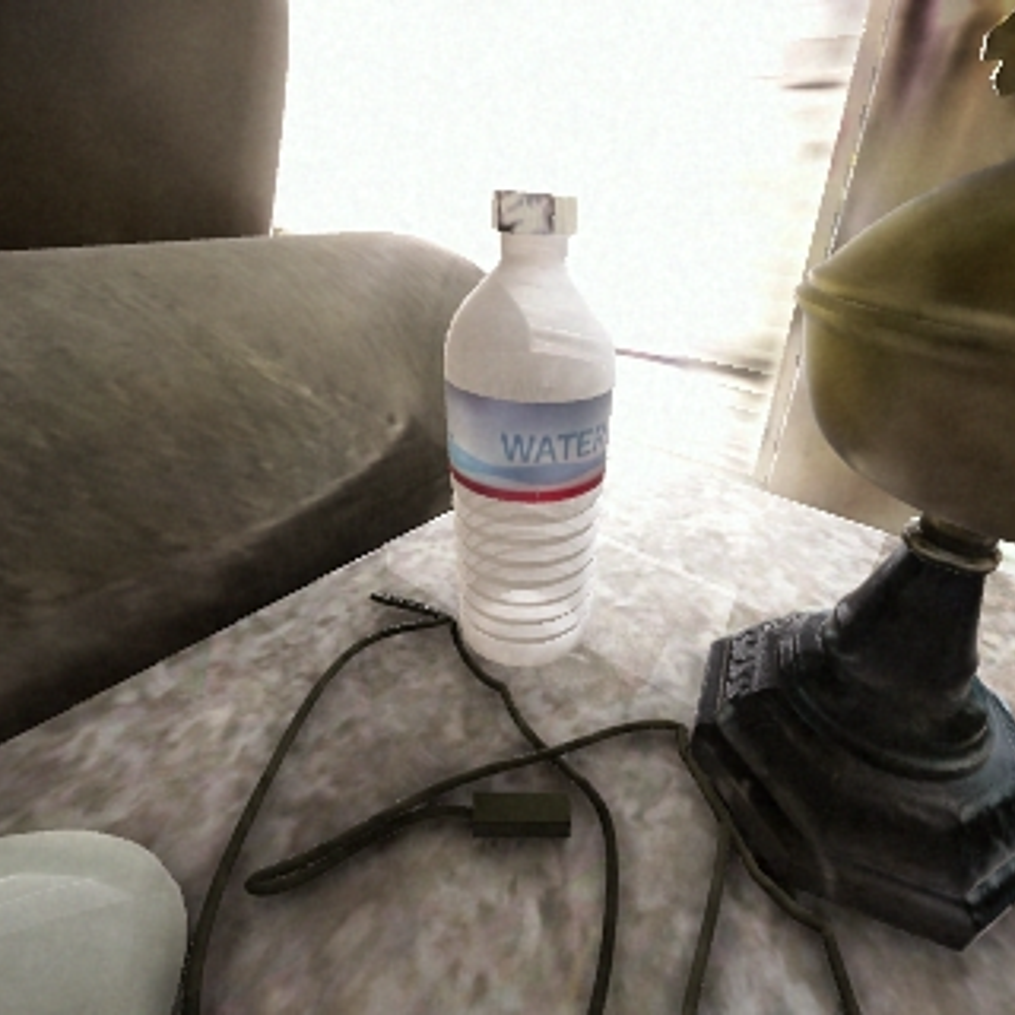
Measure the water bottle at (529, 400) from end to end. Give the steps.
True size ≈ 17.3 cm
Opposite edges: (529, 234), (529, 665)
Size in pixels = 665 - 234 = 431 px
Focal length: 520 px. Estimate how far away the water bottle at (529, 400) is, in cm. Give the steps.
Distance = focal length · true size / size in pixels = 520 · 17.3 / 431 = 20.9 cm
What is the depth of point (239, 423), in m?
0.254
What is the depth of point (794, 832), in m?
0.174
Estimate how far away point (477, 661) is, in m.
0.247
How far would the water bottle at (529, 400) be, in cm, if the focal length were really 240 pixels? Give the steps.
Distance = focal length · true size / size in pixels = 240 · 17.3 / 431 = 9.6 cm
